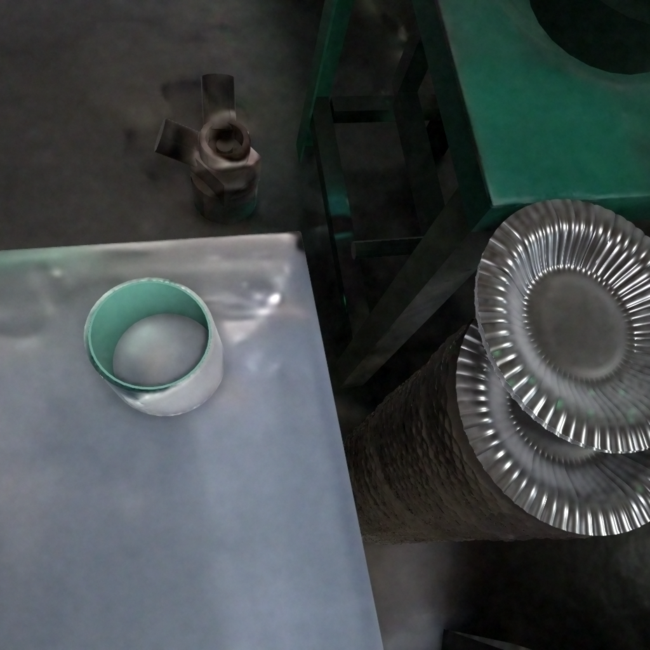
The estimated depth of the short open cylinder located at (145,291) from the camera is 40cm.
Of the two, the chunky metal fitting located at (233,182) and the spot at pixel (96,28), the one nearest the camera is the chunky metal fitting located at (233,182).
The range from the camera to the spot at pixel (166,160) is 135cm.
Judging by eye, the spot at pixel (13,384) is 39cm from the camera.
The camera is separated from the spot at pixel (352,301) by 112cm.
How much farther the spot at pixel (542,587) is than the spot at pixel (526,116) from the camera: 59cm.
